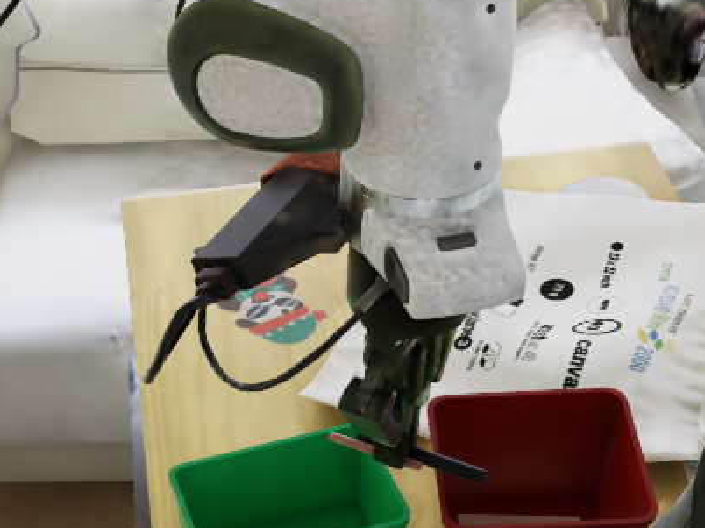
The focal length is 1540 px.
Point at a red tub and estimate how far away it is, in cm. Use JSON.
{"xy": [574, 472], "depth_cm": 109.6}
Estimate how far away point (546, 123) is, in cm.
230.1
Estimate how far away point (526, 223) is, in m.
1.35
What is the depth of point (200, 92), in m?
0.80
